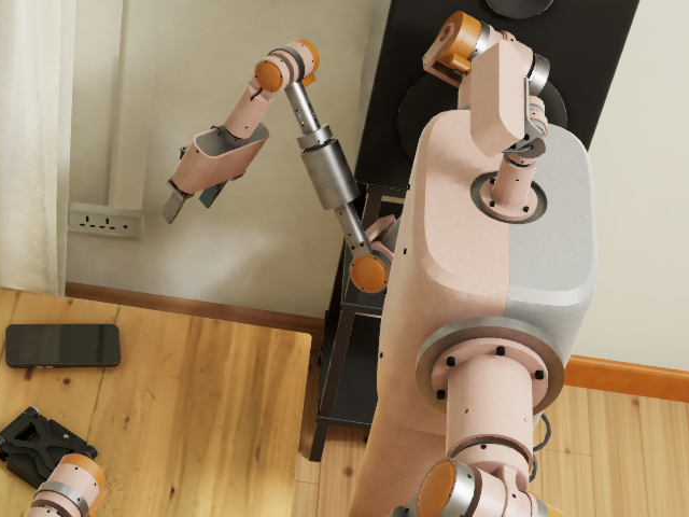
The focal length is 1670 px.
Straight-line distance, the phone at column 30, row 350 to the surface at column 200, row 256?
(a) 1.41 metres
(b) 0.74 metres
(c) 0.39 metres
b
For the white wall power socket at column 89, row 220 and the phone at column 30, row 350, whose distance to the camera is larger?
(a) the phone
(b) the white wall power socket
b
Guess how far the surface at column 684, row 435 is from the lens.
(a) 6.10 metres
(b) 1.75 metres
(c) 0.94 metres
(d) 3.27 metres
d
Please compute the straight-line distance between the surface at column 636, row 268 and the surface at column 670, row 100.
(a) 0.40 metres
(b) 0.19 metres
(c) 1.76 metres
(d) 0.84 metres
a
